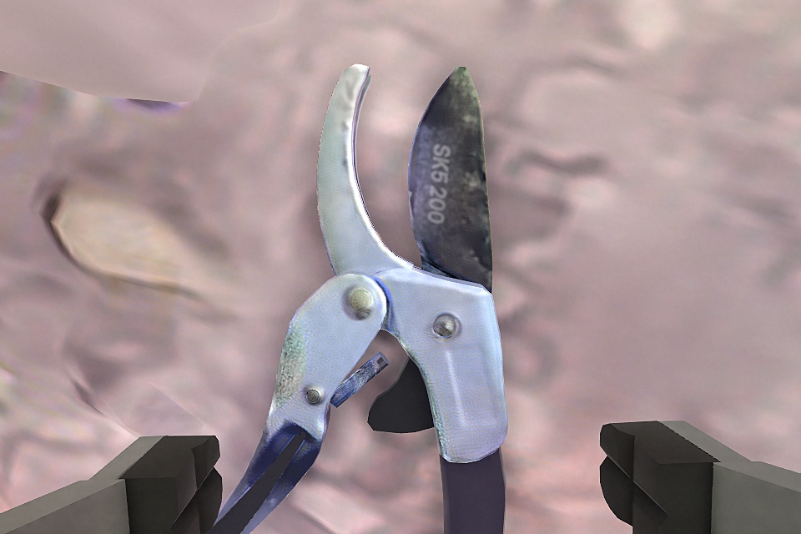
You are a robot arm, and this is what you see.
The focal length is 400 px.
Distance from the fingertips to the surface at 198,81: 12.5 centimeters.
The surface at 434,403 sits 2.9 centimeters from the gripper's fingertips.
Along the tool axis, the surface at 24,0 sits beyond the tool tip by 3.2 centimeters.
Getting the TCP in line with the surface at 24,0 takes 10.2 centimeters left and 11.0 centimeters up.
